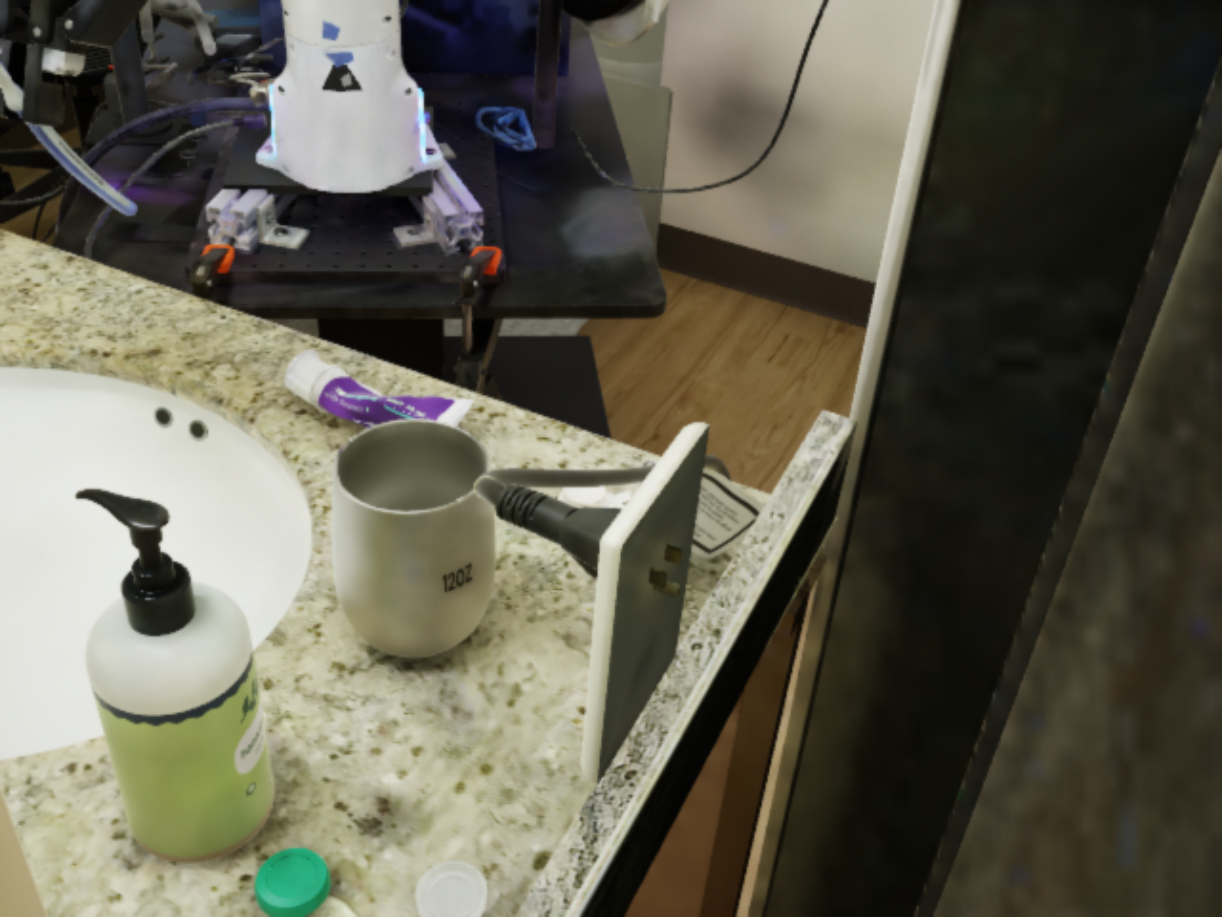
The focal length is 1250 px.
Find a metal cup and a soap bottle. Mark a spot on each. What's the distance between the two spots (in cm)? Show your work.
Metal cup: pixel (411, 585), depth ~ 62.9 cm
Soap bottle: pixel (186, 698), depth ~ 50.5 cm
Difference across the image ~ 7.8 cm
Depth difference = 62.9 - 50.5 = 12.4 cm
Distance = sqrt(difference across the image**2 + depth difference**2) = sqrt(7.8**2 + 12.4**2) = 14.6 cm
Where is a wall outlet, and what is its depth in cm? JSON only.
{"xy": [642, 631], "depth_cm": 42.7}
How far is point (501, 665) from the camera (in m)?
0.68
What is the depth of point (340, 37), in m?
1.15
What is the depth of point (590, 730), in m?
0.42
